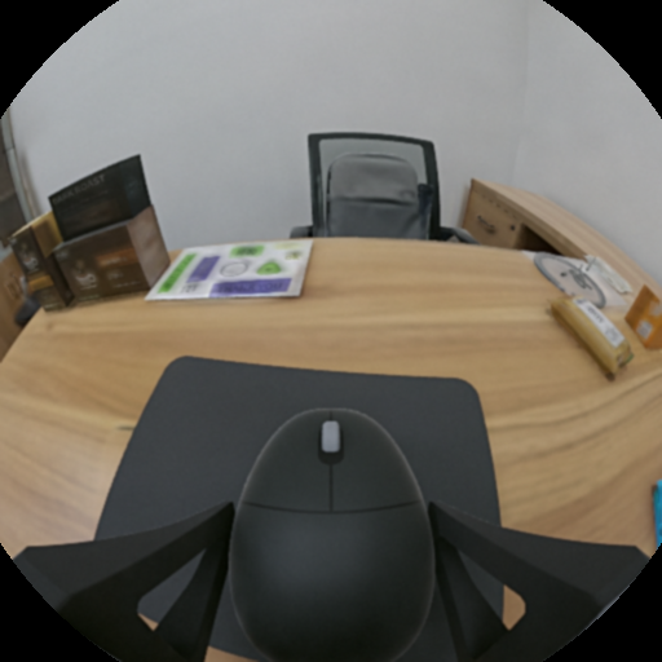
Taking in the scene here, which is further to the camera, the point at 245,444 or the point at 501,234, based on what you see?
the point at 501,234

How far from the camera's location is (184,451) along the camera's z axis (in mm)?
152

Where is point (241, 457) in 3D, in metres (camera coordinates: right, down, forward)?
(-0.057, 0.081, 0.154)

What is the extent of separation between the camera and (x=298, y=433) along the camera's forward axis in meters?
0.097

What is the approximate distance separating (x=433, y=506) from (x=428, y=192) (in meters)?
0.786

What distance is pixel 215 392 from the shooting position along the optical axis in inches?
7.45

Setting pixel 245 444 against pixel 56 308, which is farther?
pixel 56 308

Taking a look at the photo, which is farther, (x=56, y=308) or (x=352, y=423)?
(x=56, y=308)

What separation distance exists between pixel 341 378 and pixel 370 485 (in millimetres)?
129

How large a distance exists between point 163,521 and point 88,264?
33.0cm

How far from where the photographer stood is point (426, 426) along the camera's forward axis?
0.556 ft

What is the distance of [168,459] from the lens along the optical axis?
0.147 metres

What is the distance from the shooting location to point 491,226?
2.768ft

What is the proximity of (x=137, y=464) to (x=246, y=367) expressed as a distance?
0.380ft

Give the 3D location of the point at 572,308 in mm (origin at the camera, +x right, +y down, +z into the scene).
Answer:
(281, -26, 227)

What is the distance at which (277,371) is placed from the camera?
0.205m

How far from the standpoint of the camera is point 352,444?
0.089 meters
